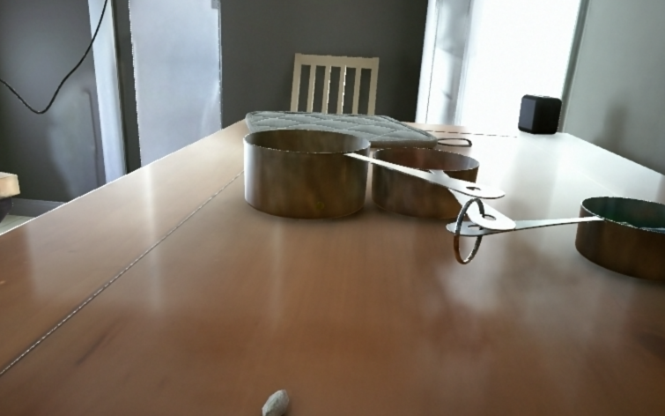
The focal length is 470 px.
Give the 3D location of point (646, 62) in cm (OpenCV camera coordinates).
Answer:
(38.3, -17.8, 58.0)

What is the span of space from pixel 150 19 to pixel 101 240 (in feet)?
6.651

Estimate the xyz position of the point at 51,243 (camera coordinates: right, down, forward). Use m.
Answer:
(-0.141, 0.018, 0.238)

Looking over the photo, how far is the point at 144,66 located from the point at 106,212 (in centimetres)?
197.9

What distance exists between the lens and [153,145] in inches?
84.90

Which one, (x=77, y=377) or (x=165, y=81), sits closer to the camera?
(x=77, y=377)

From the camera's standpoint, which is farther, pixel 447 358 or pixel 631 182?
pixel 631 182

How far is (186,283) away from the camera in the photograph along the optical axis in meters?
0.207

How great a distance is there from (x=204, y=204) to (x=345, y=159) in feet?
0.321

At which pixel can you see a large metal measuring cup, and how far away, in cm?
[334, 179], 28.4 cm

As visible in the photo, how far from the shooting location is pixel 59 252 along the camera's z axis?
0.229 m

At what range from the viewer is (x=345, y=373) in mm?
155

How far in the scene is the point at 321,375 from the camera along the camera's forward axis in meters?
0.153

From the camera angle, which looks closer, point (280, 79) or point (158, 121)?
point (158, 121)

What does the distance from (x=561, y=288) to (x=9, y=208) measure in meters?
0.781

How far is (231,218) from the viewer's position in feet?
0.943

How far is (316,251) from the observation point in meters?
0.247

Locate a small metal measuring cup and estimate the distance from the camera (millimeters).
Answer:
(594, 217), 241 millimeters

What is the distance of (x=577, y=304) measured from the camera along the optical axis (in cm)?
20.8
